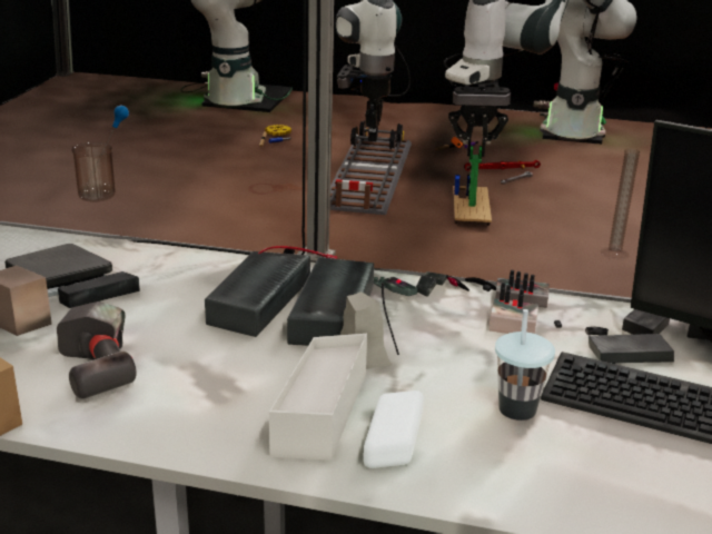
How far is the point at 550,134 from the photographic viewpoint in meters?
2.766

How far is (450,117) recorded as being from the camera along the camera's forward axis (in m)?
2.154

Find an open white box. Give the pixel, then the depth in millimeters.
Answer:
(309, 431), 1409 millimeters

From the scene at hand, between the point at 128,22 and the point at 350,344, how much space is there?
1.955m

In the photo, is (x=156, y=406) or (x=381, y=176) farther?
(x=381, y=176)

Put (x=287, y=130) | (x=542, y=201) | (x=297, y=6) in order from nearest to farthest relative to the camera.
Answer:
(x=542, y=201) → (x=287, y=130) → (x=297, y=6)

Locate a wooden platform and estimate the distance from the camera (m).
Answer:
(476, 206), 2.237 m

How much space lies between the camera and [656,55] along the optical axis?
2839mm

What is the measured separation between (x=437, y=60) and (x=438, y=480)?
186.1 centimetres

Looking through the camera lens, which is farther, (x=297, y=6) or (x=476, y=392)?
(x=297, y=6)

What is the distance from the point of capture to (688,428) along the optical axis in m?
1.503

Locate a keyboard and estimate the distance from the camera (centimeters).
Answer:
(625,404), 155.4 centimeters

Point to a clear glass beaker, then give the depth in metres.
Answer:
[99,178], 2.233 metres

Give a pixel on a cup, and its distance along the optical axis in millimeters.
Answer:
(518, 382), 1487 millimeters

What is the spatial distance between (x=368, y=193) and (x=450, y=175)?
1.110 feet

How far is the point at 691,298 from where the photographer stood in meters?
1.534

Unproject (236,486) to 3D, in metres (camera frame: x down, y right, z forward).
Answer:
(0.321, -0.175, 1.387)

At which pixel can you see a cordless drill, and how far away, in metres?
[78, 328], 1.640 metres

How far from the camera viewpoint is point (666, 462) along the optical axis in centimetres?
144.8

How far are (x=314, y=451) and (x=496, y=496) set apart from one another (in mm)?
277

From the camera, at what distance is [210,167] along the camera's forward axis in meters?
2.490

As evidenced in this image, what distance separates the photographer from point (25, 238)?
2096 mm

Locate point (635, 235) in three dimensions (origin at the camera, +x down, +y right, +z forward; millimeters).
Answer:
(-73, 641, 2172)
